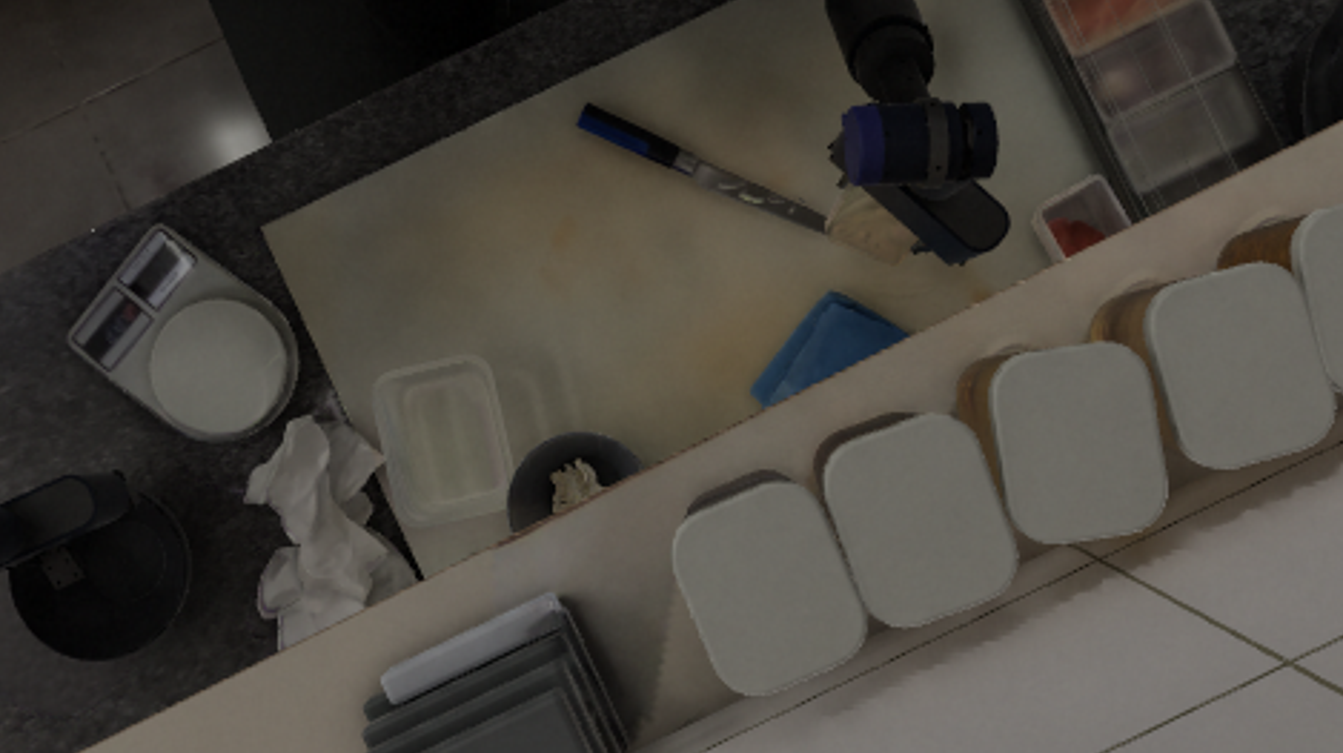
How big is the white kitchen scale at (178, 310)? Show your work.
Real size ≈ 22.5 cm
Edges: (109, 278), (280, 412)
Size in the image = √((280 − 109)² + (412 − 278)²) = 217 px
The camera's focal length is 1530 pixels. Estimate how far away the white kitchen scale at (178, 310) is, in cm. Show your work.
Distance from the camera = focal length × real size ÷ size in the image = 1530 × 22.5 ÷ 217 = 158.6 cm
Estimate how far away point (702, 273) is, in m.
1.561
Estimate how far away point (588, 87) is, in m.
1.571
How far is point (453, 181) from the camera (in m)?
1.568
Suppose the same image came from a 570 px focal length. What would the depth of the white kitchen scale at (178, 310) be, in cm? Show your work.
Distance from the camera = focal length × real size ÷ size in the image = 570 × 22.5 ÷ 217 = 59.1 cm
